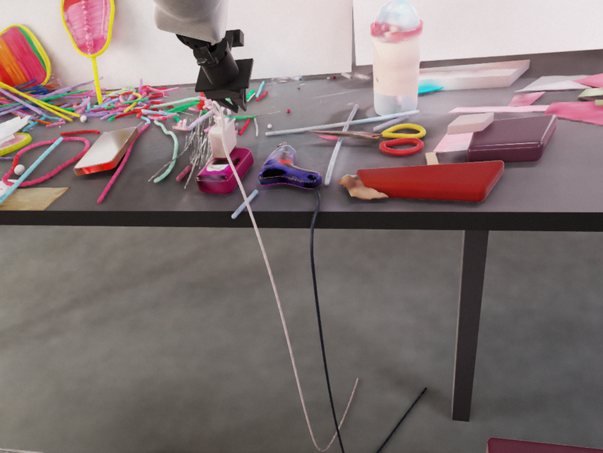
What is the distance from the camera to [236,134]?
969 mm

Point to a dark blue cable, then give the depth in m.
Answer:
[310,238], 0.709 m

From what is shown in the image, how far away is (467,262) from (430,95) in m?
0.35

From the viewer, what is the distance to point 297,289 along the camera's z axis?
165.9 centimetres

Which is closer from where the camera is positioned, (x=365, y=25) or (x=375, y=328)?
(x=365, y=25)

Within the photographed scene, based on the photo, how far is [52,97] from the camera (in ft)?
4.10

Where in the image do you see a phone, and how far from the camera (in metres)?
(112,145), 0.985 metres

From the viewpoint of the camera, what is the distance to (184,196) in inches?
32.63

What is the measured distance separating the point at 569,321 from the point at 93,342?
144.0 cm

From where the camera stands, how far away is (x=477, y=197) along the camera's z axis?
0.69 meters

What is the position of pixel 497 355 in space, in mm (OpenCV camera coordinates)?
(531, 350, 1341)

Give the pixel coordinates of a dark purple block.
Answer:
(493, 135)

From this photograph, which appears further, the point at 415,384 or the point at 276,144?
the point at 415,384

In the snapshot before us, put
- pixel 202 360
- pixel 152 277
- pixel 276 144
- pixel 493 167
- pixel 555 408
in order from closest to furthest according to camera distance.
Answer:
pixel 493 167 < pixel 276 144 < pixel 555 408 < pixel 202 360 < pixel 152 277

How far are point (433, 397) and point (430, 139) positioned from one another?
0.72 metres

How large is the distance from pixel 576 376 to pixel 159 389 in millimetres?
1113

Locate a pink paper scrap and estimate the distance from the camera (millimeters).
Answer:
[480,108], 930 millimeters

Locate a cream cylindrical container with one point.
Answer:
(404, 72)

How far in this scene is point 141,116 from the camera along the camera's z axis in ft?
3.72

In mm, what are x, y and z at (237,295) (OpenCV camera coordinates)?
(-216, 232, 1679)

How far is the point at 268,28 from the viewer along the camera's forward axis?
1163 mm

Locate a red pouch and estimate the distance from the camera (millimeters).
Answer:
(410, 184), 718 millimeters

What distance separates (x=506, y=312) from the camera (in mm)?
1456
